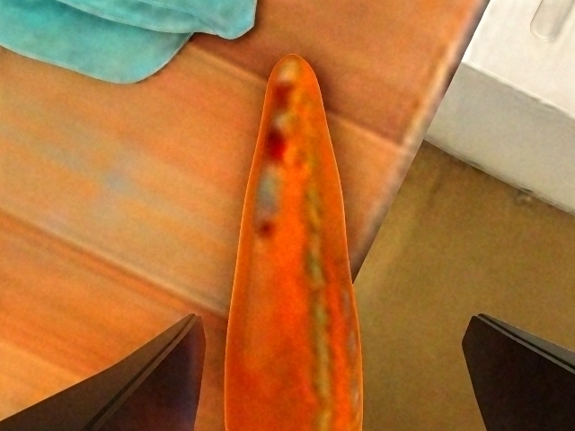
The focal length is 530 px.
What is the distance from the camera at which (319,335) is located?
0.110m

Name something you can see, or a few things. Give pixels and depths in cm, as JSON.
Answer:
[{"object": "orange carrot", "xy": [311, 305], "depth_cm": 11.1}]

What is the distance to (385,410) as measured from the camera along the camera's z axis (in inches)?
9.55

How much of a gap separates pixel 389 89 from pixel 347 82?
11 millimetres

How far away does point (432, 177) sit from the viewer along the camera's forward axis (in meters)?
0.238

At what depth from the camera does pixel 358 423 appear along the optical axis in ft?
0.374

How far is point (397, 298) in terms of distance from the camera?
0.788ft

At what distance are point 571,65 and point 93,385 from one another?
0.439ft

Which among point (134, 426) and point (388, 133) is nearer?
point (134, 426)

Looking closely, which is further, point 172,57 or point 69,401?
point 172,57

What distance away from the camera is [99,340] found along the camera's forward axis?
137mm

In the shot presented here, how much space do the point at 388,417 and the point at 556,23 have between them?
179 millimetres

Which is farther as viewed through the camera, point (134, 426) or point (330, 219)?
point (330, 219)

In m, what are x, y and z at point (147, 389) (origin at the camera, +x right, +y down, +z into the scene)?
(-0.020, 0.025, 0.075)

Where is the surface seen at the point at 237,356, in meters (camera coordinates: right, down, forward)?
(-0.011, 0.030, 0.113)

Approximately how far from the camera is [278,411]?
107 millimetres

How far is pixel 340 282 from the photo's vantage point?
116 millimetres

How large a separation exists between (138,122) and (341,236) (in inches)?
2.36
